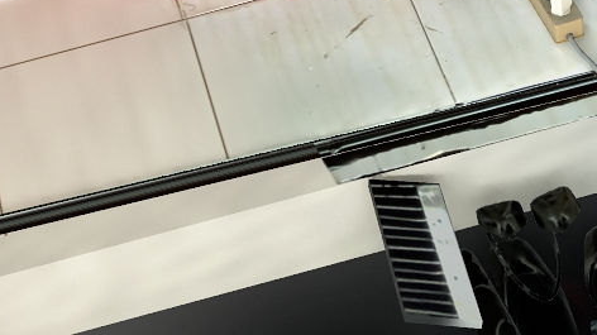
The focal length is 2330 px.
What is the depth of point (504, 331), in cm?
382.2
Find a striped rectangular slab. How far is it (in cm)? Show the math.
Location: (424, 263)
Opposite edges: (388, 264), (459, 244)
Span in pixels = √((459 − 388)² + (264 − 244)²) = 74 px
Real span ≈ 12.3 cm
Depth = focal length × real span / span in pixels = 2330 × 12.3 / 74 = 387.3 cm
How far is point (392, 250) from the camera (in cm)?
388.9
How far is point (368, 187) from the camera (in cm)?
401.2
